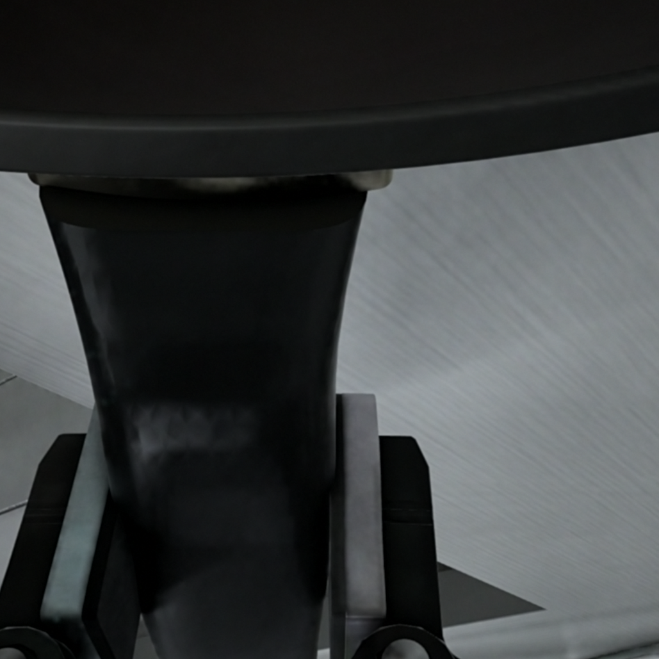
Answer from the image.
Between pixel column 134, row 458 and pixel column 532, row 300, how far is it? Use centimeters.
16.1 cm
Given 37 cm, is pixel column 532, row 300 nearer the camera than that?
yes
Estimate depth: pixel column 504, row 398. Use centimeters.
29.0 cm
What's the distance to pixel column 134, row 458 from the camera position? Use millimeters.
101 mm
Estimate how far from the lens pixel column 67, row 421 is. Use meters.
1.016 m
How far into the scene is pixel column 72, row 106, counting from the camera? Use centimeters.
7.0 cm
